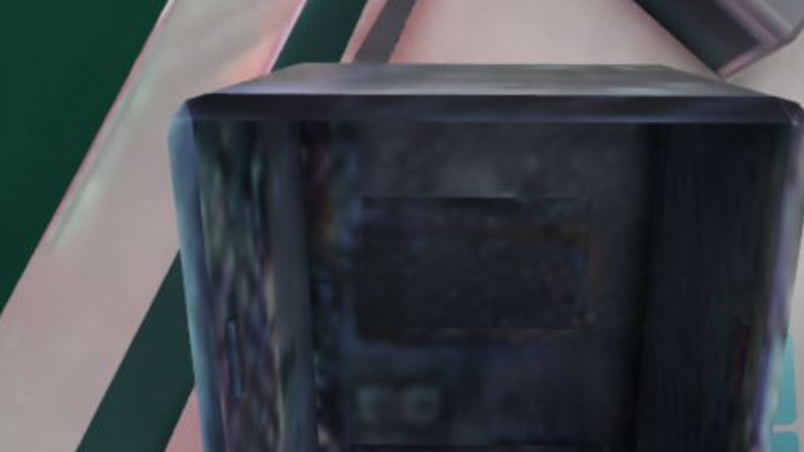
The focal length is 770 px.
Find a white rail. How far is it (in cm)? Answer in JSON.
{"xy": [211, 23], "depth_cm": 25.6}
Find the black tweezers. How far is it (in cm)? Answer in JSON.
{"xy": [388, 37], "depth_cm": 25.4}
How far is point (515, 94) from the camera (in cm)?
6.4
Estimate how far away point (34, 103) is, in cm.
25.8
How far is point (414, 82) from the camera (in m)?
0.074
